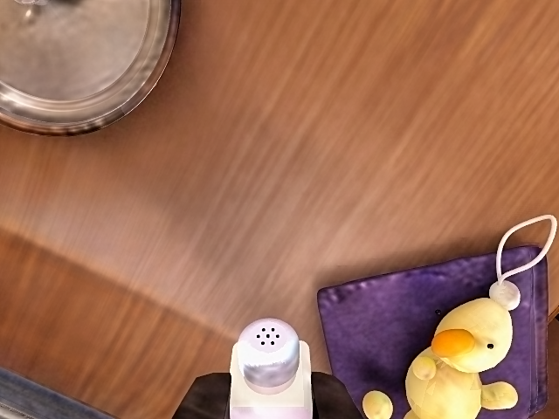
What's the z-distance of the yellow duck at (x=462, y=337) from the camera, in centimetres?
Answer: About 17 centimetres.
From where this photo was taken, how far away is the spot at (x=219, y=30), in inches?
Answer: About 7 inches.
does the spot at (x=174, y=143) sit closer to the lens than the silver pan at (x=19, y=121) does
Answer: Nope.
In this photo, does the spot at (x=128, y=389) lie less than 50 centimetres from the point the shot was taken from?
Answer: Yep.
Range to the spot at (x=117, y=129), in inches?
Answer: About 7 inches.
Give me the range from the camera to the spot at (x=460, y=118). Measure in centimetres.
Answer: About 18 centimetres.
